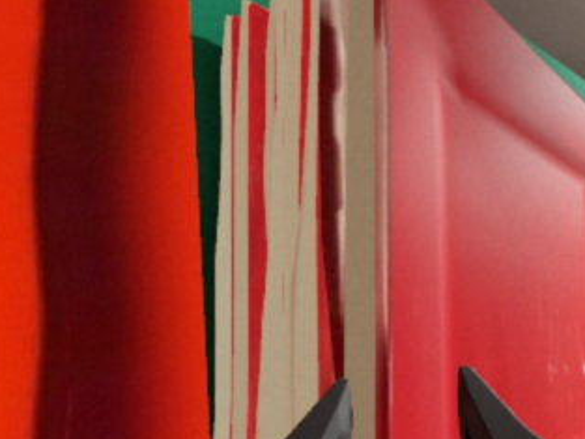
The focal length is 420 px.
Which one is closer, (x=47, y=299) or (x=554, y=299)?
(x=47, y=299)

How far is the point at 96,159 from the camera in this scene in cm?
13.2

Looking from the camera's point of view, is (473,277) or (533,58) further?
(533,58)

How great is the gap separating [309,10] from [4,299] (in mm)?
122

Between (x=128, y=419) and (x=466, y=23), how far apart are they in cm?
18.0

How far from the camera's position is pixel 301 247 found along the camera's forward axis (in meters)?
0.130

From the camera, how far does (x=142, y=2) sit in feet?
0.483

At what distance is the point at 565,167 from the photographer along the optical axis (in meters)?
0.229

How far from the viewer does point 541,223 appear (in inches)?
7.92

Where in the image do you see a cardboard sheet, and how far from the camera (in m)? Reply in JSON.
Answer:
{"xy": [243, 333], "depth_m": 0.167}

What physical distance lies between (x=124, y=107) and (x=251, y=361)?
0.298 feet

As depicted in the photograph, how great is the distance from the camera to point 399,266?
118 millimetres

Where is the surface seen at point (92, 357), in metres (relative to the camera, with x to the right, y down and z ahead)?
(-0.047, 0.035, 0.123)

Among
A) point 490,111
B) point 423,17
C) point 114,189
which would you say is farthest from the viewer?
point 490,111

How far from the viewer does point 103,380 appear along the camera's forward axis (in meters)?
0.123

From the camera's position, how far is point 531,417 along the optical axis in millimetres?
167

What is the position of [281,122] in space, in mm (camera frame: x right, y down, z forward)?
(-1, -34, 161)
